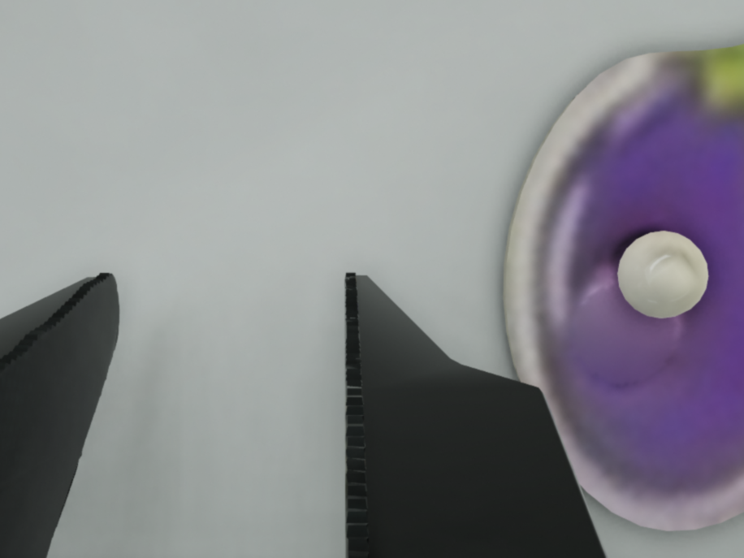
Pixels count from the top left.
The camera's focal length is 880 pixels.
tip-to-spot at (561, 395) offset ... Right by 0.043 m; down by 0.027 m; forward by 0.023 m
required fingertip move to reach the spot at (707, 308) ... Right by 0.064 m; down by 0.015 m; forward by 0.027 m
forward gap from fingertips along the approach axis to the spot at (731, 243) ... 0.030 m
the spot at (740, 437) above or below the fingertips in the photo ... Below
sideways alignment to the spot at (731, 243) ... Right by 0.067 m
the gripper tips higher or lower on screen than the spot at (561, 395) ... Higher
